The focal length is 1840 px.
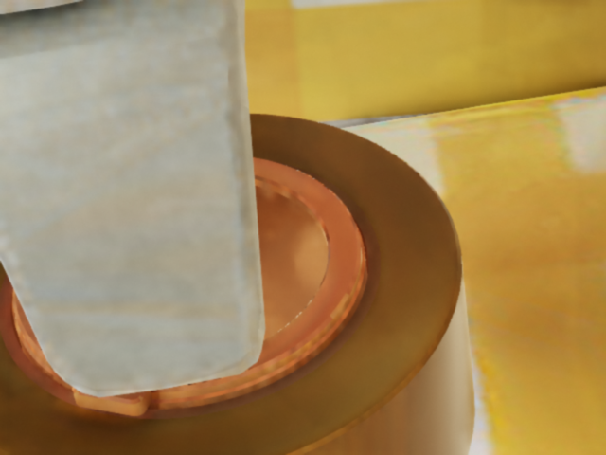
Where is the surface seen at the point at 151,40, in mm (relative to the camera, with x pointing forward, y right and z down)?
(294, -24, -30)

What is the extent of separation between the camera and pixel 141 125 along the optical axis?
29.5cm

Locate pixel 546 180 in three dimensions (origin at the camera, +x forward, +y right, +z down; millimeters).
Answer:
(560, 74, -14)

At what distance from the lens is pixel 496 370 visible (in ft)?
1.628

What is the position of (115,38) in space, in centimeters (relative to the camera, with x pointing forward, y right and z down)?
(29.4, -3.0, -3.0)

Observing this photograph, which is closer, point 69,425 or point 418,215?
point 69,425

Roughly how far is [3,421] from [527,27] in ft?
0.911

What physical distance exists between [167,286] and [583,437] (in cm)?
19.1

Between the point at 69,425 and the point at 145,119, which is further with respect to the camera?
the point at 69,425

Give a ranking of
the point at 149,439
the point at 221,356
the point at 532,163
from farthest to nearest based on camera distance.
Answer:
the point at 532,163, the point at 149,439, the point at 221,356

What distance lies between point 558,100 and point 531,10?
0.032 meters

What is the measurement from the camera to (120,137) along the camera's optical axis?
296 mm

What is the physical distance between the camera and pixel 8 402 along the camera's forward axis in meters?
0.362

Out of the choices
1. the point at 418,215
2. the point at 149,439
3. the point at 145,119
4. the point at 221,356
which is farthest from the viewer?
the point at 418,215

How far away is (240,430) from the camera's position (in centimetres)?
34.9

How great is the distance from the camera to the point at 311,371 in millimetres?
358

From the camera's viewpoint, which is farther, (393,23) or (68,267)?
(393,23)

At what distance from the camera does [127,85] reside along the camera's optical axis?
29.4 cm

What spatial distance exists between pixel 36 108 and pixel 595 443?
0.222 meters

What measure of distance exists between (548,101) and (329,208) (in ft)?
0.724

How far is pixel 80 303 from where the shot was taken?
1.021ft

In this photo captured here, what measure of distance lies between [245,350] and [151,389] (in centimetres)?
1.9

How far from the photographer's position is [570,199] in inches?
21.68
